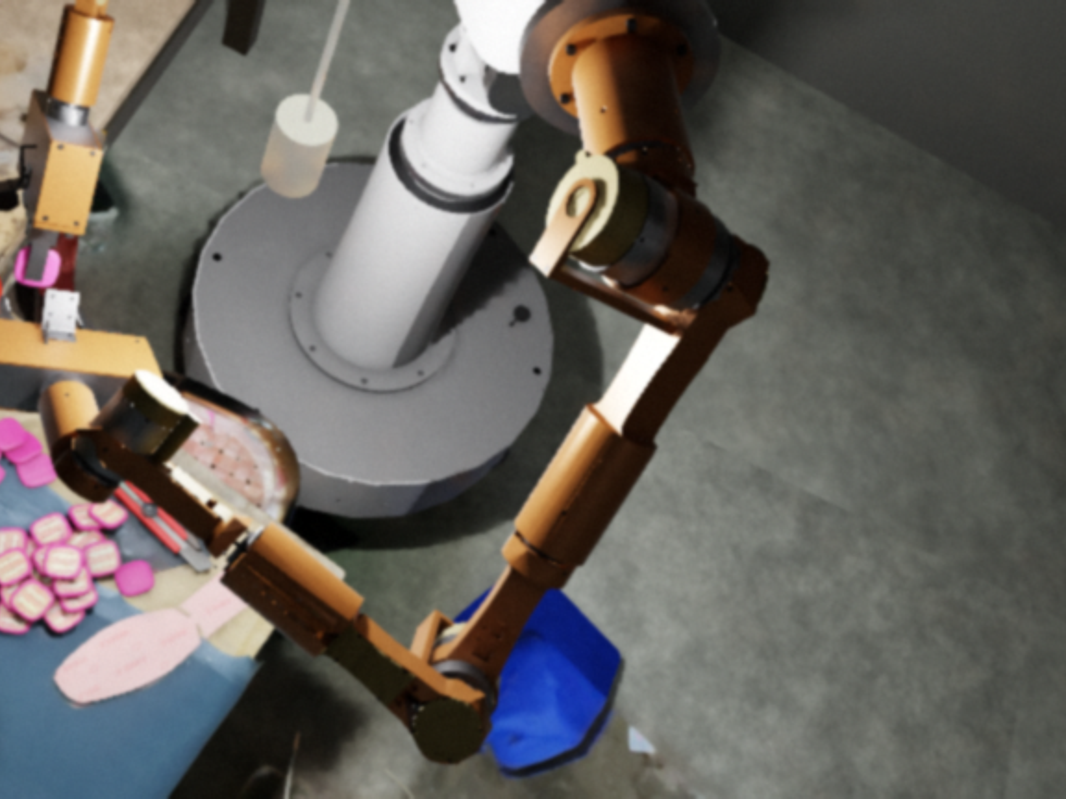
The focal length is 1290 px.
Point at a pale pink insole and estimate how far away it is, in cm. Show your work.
Location: (117, 664)
Edge pixels: (137, 614), (166, 672)
Apparent size = sqrt((166 - 137)^2 + (672 - 614)^2) = 65 px
Physical size: about 7.6 cm
Distance from the camera = focal length * physical size / apparent size = 1290 * 7.6 / 65 = 150.8 cm
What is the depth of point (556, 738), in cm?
206.8
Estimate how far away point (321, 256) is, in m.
1.922
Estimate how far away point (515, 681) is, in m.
2.032
